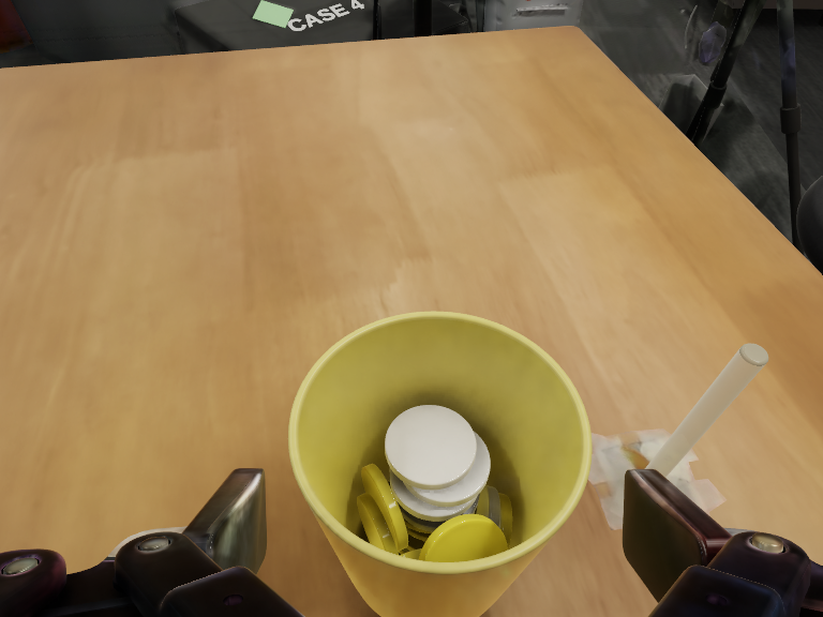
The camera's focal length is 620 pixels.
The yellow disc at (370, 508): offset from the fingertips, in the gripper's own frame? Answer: Measured from the fingertips in gripper coordinates, the yellow disc at (370, 508) lies 2.1 cm to the left, 2.1 cm down and 3.5 cm forward.
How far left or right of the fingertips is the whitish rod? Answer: With respect to the gripper tips, the lateral displacement of the whitish rod is 8.3 cm to the right.
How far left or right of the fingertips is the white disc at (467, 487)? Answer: With respect to the gripper tips, the lateral displacement of the white disc at (467, 487) is 0.9 cm to the right.
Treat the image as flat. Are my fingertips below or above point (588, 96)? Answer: The fingertips appear below point (588, 96) in the image.
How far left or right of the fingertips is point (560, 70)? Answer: With respect to the gripper tips, the lateral displacement of point (560, 70) is 10.9 cm to the right.
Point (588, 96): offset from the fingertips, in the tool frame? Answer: In the end effector's own frame, reaching point (588, 96) takes a move of 12.2 cm to the right, 17.2 cm up and 31.2 cm forward.
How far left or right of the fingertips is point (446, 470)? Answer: With respect to the gripper tips, the lateral displacement of point (446, 470) is 0.2 cm to the right.
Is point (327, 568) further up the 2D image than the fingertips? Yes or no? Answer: No.
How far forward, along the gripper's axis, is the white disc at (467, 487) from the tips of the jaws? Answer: The remaining forward travel before the fingers are even with the white disc at (467, 487) is 2.4 cm.
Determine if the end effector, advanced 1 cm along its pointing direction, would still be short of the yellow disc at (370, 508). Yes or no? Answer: yes
